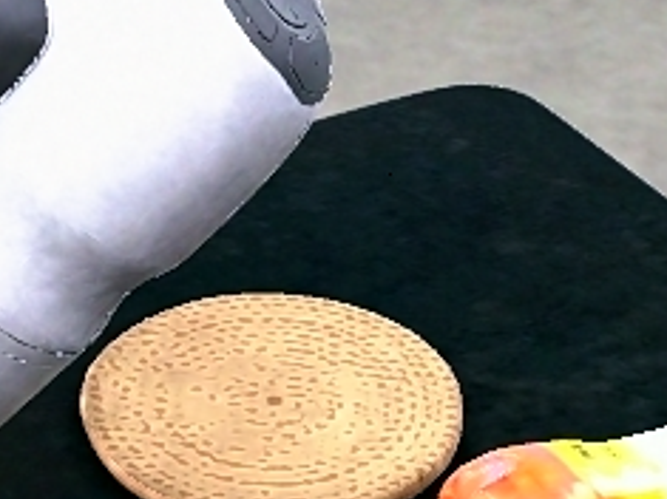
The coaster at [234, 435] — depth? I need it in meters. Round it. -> 1.5 metres.
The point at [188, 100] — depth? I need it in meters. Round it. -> 1.1 metres.
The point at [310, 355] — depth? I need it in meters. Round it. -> 1.5 metres.
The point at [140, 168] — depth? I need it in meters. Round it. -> 1.1 metres.
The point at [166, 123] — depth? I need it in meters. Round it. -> 1.1 metres.
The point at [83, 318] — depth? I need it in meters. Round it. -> 1.1 metres.
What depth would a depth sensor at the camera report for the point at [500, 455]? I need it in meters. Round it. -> Roughly 1.4 metres from the viewpoint.
